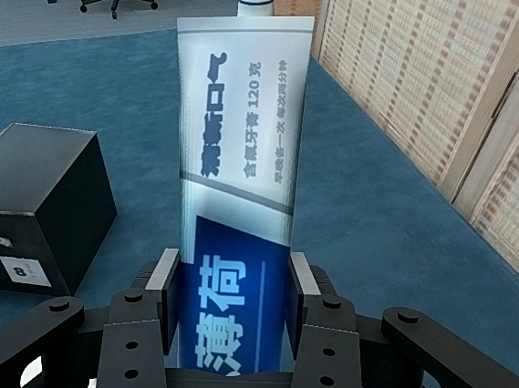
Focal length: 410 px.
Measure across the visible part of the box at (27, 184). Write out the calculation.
Real span ≈ 14.5 cm
Endpoints: (17, 291), (34, 124)
Span in pixels = √((34 − 17)² + (291 − 124)²) = 168 px
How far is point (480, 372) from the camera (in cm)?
8.4
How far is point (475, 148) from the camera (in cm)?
40.7
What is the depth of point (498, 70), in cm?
37.1
